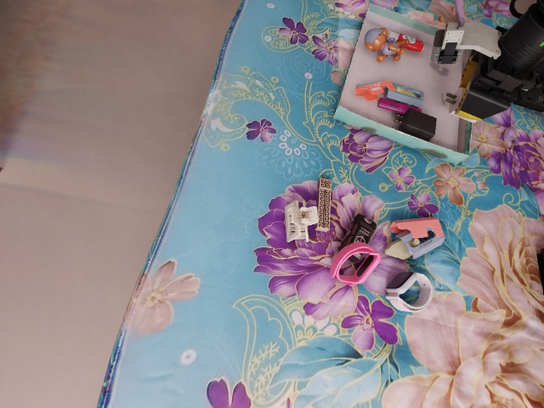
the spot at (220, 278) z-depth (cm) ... 35.4
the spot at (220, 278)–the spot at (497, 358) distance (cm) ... 37.8
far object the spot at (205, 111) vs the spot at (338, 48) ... spot at (338, 48)
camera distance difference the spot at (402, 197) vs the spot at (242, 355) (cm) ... 12.7
